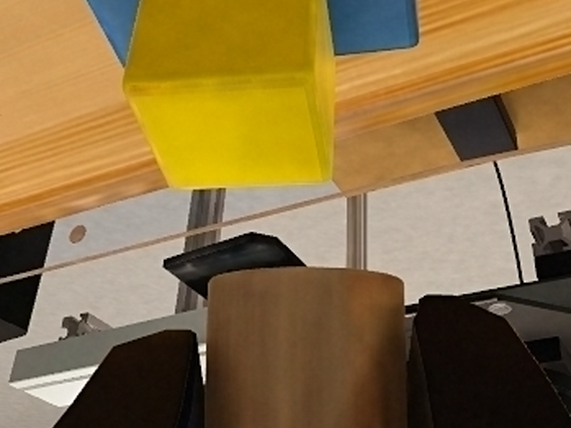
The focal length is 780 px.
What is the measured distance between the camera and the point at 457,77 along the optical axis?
0.786 ft

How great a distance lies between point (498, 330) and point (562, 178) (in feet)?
3.794

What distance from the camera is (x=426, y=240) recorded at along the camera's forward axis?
1.354 metres

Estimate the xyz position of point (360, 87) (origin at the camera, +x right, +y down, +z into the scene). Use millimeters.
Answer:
(24, -40, 246)

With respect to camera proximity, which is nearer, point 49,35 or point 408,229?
point 49,35

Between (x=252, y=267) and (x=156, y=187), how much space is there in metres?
0.103

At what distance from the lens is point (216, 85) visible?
118mm

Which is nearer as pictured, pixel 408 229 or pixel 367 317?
pixel 367 317

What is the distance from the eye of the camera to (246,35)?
0.398 feet

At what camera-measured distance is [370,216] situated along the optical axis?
129.8 cm

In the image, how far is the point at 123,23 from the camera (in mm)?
149

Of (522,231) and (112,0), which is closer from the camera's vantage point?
(112,0)

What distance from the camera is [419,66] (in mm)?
236

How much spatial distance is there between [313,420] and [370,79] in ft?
0.537

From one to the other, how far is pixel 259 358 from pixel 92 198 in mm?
224

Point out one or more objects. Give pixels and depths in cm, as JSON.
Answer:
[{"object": "yellow block", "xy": [267, 115], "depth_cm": 12.3}]

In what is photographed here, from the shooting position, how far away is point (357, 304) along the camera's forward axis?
9.9cm

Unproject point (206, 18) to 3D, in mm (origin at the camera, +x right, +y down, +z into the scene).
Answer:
(-12, -31, 125)
